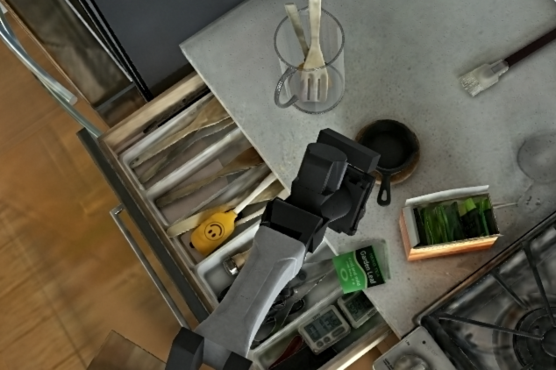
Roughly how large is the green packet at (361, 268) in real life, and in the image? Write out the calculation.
True span ≈ 7.0 cm
Edge pixels: (338, 276), (378, 264)
Apparent span = sqrt((378 - 338)^2 + (276 - 264)^2) = 42 px
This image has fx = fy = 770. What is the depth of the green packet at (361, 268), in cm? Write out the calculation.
Depth = focal length * true span / apparent span = 770 * 7.0 / 42 = 128.3 cm
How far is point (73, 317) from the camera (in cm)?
224.9
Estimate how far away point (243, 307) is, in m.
0.89
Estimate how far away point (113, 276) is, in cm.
227.5
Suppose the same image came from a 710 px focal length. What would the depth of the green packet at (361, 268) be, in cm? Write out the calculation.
Depth = focal length * true span / apparent span = 710 * 7.0 / 42 = 118.3 cm
